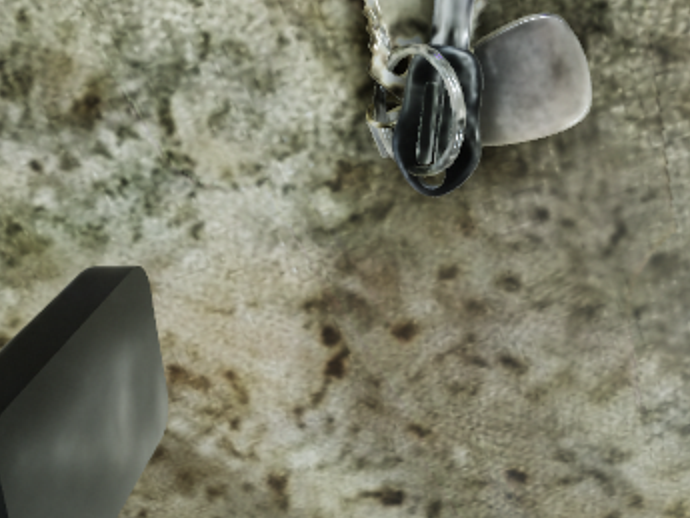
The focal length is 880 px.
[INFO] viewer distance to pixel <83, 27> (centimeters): 19.3
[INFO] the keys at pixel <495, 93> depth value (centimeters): 18.2
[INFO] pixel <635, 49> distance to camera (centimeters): 17.9
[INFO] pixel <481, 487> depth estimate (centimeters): 22.4
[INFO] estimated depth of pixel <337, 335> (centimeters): 21.3
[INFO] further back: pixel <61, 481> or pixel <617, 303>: pixel <617, 303>
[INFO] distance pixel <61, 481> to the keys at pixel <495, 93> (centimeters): 12.7
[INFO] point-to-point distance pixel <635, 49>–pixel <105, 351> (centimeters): 13.2
